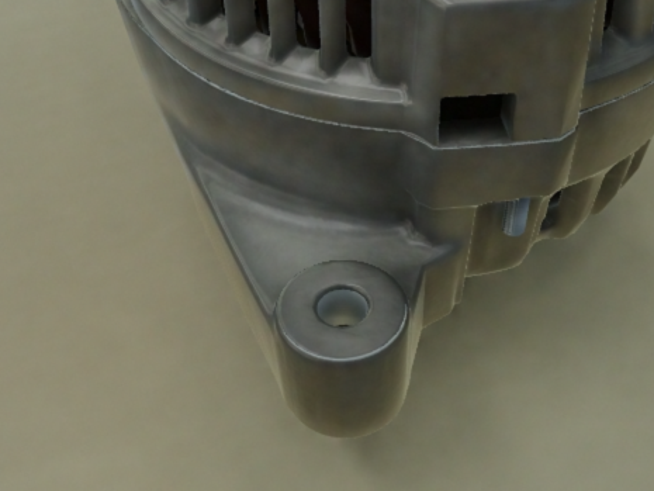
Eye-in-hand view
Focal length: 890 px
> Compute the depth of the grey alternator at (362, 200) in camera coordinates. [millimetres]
178 millimetres
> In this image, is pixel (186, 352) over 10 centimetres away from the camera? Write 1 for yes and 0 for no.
1
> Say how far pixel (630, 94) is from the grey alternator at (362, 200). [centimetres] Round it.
6 centimetres
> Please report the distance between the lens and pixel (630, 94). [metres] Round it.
0.17 metres
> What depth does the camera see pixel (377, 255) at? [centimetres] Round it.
18 centimetres
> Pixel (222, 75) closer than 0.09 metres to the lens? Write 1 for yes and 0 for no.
0
